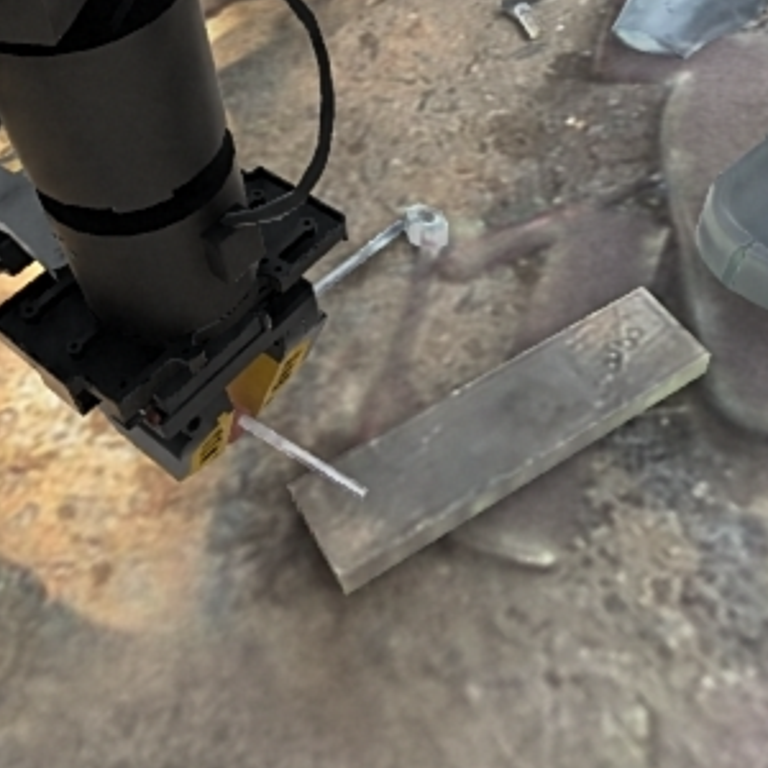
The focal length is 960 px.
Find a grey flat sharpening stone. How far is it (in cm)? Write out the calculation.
Position in the image: (480, 433)
Edges: (315, 540), (688, 330)
Size in pixels = sqrt((688 - 315)**2 + (540 - 330)**2) = 428 px
Real size ~ 19.2 cm
Depth = focal length * real size / size in pixels = 960 * 19.2 / 428 = 43.1 cm
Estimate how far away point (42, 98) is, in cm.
21.8
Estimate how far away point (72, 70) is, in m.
0.21
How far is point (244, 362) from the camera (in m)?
0.30
